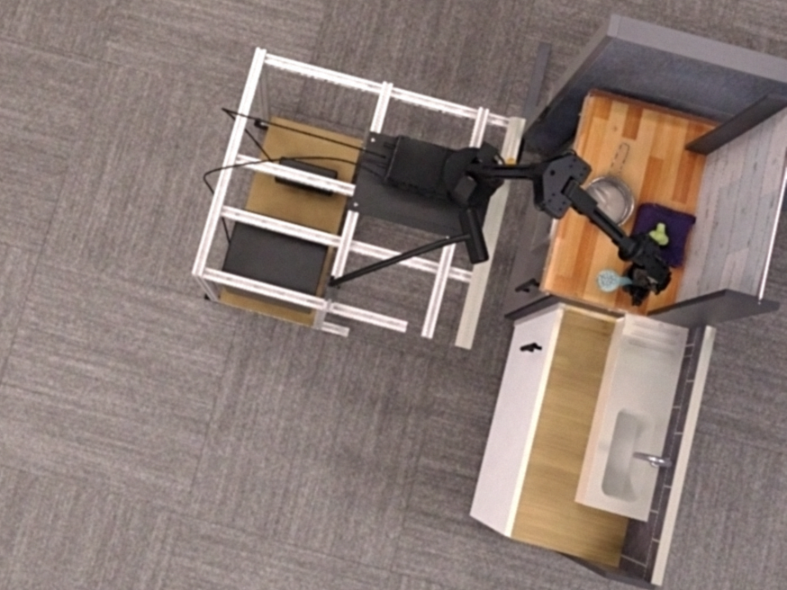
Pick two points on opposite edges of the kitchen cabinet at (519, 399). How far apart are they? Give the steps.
Physical size ≈ 45.4 cm
Edges: (489, 526), (539, 316)
Apparent size = √((539 − 489)² + (526 − 316)²) = 216 px
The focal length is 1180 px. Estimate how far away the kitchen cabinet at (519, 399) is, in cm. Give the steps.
Distance = focal length × physical size / apparent size = 1180 × 45.4 / 216 = 248.0 cm
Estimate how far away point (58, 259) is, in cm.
282.5
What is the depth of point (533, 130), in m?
2.770
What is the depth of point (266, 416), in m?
2.781
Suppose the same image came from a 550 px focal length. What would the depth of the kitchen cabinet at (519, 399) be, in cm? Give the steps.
Distance = focal length × physical size / apparent size = 550 × 45.4 / 216 = 115.6 cm
